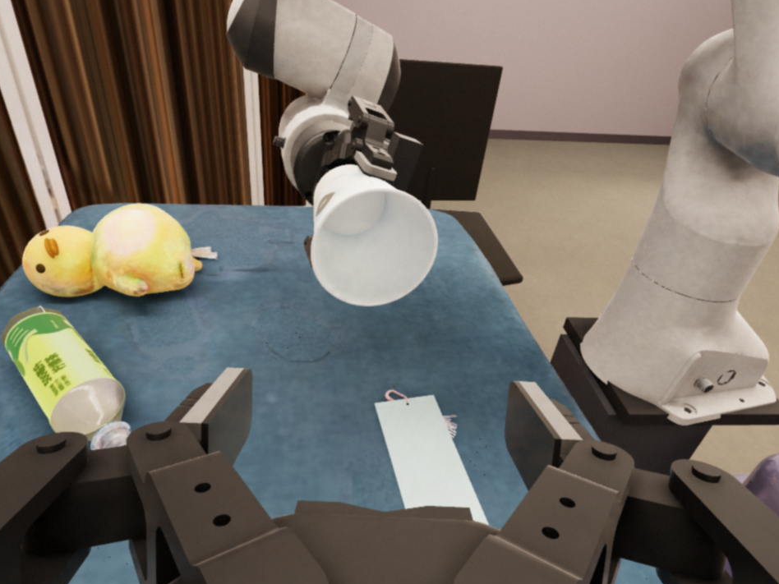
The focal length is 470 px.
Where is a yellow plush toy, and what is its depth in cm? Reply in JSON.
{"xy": [146, 236], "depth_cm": 58.8}
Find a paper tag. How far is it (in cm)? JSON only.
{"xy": [433, 454], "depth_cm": 46.2}
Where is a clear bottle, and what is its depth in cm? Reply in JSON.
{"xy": [72, 375], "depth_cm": 43.0}
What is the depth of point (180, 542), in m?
0.063
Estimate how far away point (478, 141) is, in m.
1.539
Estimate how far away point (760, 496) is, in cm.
47.5
